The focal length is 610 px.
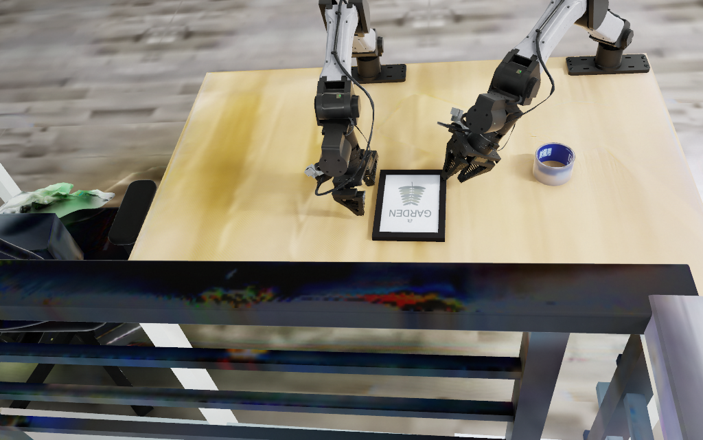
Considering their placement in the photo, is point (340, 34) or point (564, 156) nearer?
point (340, 34)

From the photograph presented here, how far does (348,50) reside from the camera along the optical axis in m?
1.214

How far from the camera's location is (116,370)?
1.903m

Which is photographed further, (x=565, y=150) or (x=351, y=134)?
(x=565, y=150)

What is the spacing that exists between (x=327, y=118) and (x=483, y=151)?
0.328 metres

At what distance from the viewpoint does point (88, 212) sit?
1941mm

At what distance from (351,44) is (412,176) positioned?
334 millimetres

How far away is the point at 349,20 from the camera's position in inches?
48.49

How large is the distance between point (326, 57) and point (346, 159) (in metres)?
0.212

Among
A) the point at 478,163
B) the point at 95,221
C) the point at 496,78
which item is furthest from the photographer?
the point at 95,221

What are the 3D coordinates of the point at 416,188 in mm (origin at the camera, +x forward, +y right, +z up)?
(1377, 146, 72)

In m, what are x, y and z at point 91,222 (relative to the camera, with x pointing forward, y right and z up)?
(1.908, -0.808, -0.007)

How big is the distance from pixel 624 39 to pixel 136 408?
5.630ft

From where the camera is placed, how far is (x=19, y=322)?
159.3cm

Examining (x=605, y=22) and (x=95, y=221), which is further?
(x=95, y=221)

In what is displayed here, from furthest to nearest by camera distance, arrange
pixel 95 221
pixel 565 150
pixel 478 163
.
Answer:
pixel 95 221, pixel 565 150, pixel 478 163

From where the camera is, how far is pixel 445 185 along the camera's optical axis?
136.5 centimetres

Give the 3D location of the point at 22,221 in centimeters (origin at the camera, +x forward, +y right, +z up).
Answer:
(169.8, -91.1, -0.5)

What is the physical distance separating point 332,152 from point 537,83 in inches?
16.23

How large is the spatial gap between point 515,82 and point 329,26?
0.386 meters

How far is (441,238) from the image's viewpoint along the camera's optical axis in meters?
1.270

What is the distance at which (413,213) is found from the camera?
1328 mm

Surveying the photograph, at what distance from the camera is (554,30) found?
1.190 metres
